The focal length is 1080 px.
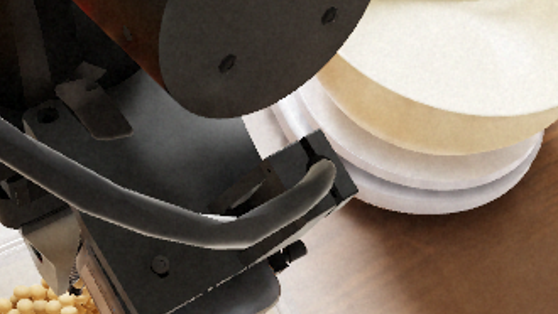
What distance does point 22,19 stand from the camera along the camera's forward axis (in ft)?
0.905

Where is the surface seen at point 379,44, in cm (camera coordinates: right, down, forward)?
(5.5, -6.1, 59.1)

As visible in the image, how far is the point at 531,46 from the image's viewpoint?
1.954 ft

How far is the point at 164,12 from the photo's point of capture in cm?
19.2

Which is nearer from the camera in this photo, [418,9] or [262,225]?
[262,225]

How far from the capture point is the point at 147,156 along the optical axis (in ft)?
0.929

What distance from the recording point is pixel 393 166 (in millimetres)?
549

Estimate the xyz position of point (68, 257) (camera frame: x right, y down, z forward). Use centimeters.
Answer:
(-6.8, 3.2, 34.7)

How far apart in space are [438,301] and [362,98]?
117mm

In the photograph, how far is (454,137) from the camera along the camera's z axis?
51.0 cm

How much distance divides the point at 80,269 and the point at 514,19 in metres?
0.380

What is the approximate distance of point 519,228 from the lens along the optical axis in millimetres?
586

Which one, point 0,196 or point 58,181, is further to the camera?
point 0,196

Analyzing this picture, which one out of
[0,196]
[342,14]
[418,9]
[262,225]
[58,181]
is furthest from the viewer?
[418,9]

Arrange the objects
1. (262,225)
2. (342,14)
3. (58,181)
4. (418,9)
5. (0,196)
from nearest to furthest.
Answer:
1. (58,181)
2. (262,225)
3. (342,14)
4. (0,196)
5. (418,9)

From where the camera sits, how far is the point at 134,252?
0.273 metres

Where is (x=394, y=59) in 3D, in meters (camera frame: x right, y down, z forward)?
(0.063, -0.052, 0.586)

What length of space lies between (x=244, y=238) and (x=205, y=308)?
9.5 centimetres

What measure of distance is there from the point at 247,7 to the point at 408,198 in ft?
1.182

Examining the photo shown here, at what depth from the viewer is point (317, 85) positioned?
22.54 inches

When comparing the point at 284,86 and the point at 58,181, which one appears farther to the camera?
the point at 284,86
